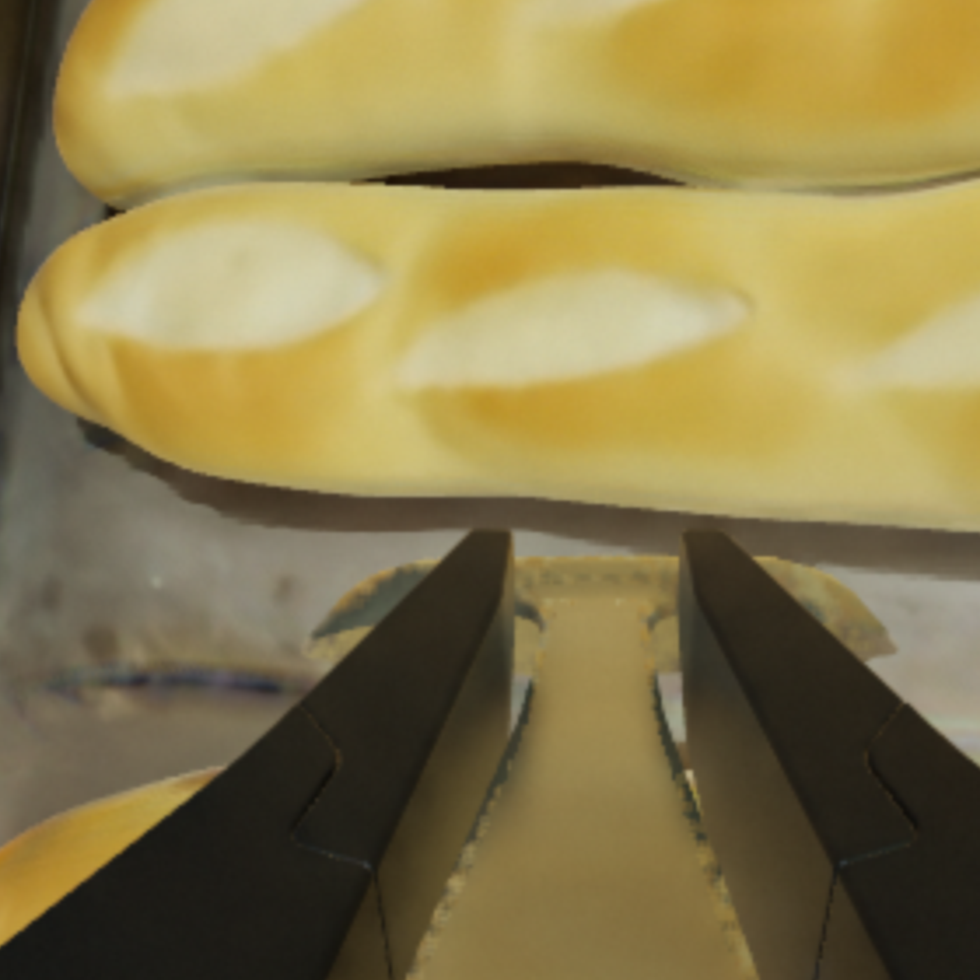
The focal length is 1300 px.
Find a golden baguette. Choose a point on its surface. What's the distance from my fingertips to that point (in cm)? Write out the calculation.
Where the fingertips would meet: pixel (612, 555), depth ≈ 12.6 cm
Golden baguette: pixel (722, 376), depth ≈ 26.1 cm
Ahead = object depth - fingertip depth = 26.1 - 12.6 = 13.5 cm
Right of the fingertips ≈ 2.5 cm
Down from the fingertips ≈ -2.0 cm
Straight-line distance = √(ahead² + right² + down²) = √(13.5² + 2.5² + (-2.0)²) = 13.9 cm
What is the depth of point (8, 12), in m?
0.421
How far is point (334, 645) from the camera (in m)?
0.213
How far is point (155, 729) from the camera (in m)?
0.363
